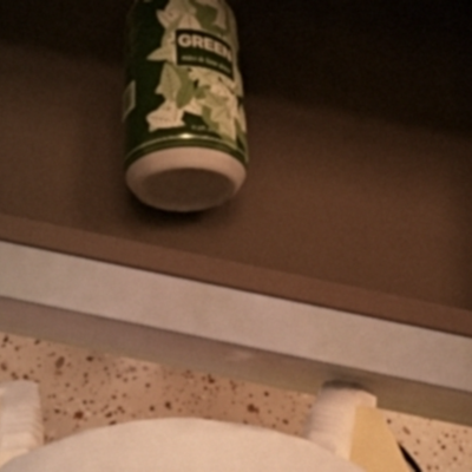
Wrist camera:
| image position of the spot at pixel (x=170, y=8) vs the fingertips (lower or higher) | higher |
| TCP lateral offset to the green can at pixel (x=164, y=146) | 0.8cm to the left |
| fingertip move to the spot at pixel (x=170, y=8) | 0.7cm to the left, 17.8cm up, 6.0cm forward |
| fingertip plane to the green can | 3.0cm |
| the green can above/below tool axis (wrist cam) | 10.3cm up |
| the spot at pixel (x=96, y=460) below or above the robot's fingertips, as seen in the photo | below |
